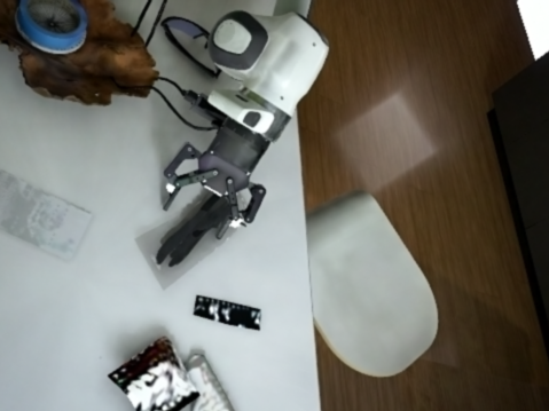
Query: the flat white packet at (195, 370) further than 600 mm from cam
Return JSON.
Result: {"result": true}
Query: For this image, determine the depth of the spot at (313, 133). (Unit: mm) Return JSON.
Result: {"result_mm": 2384}
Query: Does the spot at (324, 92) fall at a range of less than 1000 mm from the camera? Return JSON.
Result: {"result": false}
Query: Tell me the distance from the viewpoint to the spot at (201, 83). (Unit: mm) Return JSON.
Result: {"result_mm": 1139}
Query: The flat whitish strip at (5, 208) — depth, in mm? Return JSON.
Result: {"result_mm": 841}
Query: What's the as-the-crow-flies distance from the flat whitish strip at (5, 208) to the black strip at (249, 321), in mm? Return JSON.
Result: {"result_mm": 369}
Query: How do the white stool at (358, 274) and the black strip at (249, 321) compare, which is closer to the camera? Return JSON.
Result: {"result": "black strip"}
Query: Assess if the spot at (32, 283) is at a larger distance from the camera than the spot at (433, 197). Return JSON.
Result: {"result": false}
